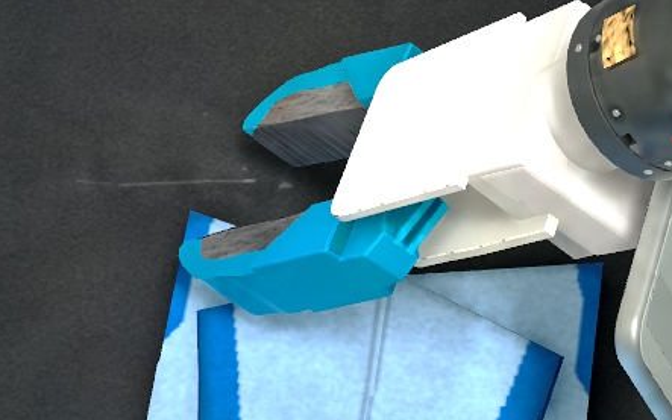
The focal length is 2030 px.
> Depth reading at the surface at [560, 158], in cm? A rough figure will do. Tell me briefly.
Roughly 61 centimeters from the viewpoint.
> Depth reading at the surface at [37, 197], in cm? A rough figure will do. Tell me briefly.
Roughly 80 centimeters from the viewpoint.
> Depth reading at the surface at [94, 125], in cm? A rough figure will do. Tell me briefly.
Roughly 82 centimeters from the viewpoint.
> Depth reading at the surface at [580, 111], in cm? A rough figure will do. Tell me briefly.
Roughly 58 centimeters from the viewpoint.
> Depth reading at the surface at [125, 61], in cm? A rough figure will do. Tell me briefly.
Roughly 83 centimeters from the viewpoint.
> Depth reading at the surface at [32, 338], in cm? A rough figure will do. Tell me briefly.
Roughly 77 centimeters from the viewpoint.
